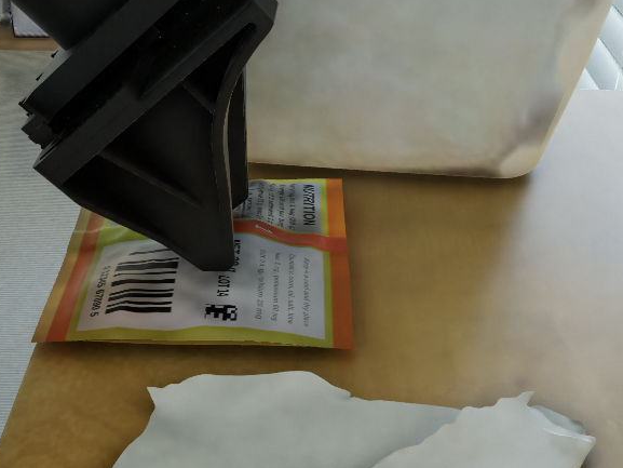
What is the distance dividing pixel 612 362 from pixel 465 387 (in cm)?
6.1

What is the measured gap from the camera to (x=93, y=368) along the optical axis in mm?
340

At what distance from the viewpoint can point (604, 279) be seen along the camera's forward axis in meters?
0.393

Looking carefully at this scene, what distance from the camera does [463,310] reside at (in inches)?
14.68

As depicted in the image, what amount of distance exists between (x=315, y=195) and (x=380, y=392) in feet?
0.411

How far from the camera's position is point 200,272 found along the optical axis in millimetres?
365

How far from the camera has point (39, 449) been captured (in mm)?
307

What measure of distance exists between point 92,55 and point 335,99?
0.500 feet

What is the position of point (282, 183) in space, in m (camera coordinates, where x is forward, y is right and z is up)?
(0.437, -0.014, 0.024)

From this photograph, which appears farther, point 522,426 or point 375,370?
point 375,370

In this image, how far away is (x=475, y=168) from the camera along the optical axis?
1.490ft

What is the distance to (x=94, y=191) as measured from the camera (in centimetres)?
33.3

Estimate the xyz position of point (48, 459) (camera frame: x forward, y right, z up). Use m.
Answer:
(0.303, -0.087, -0.075)

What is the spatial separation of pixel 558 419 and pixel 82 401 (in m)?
0.168

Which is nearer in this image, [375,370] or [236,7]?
[236,7]

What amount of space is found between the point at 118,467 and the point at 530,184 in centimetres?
26.4

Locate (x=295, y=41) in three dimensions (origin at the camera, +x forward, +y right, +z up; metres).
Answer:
(0.410, -0.007, 0.086)

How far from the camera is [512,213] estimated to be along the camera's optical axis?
1.432ft

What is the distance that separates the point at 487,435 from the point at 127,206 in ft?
0.511

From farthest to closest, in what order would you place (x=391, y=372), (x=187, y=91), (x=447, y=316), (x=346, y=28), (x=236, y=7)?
(x=346, y=28)
(x=447, y=316)
(x=391, y=372)
(x=187, y=91)
(x=236, y=7)

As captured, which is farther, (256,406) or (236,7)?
(256,406)

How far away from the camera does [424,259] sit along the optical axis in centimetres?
40.3

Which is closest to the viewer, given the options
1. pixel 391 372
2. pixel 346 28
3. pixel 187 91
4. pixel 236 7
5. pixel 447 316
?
pixel 236 7
